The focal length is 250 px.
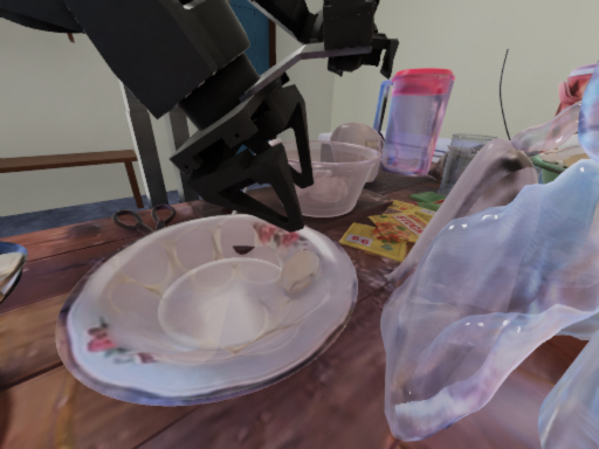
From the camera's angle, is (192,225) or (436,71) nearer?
(192,225)

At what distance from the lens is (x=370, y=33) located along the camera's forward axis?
5.00 inches

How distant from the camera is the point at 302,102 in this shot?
0.681ft

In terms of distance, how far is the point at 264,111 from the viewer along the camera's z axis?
0.161m

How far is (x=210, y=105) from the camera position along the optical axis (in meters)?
0.152

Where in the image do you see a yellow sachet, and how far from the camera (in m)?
(413,208), 0.426 m

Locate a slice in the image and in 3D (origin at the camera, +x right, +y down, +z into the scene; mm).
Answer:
[300, 264], at (1, 40, 246)

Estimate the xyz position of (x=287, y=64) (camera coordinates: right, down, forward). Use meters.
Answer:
(-0.007, -0.090, 0.141)

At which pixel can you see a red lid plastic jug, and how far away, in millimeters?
(417, 98), 554 millimeters

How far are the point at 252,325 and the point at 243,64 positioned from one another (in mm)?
185

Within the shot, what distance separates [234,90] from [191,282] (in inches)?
7.04

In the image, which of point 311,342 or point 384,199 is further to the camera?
point 384,199

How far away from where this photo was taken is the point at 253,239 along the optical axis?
294mm

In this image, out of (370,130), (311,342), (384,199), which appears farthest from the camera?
(370,130)

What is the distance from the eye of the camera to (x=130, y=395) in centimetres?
12.1

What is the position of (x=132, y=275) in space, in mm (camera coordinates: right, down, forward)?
(-147, 45, 220)

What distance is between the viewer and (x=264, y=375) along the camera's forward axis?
0.133 metres

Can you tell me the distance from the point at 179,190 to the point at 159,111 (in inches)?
29.76

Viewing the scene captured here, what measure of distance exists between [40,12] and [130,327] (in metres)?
0.191

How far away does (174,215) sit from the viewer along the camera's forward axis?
1.231ft
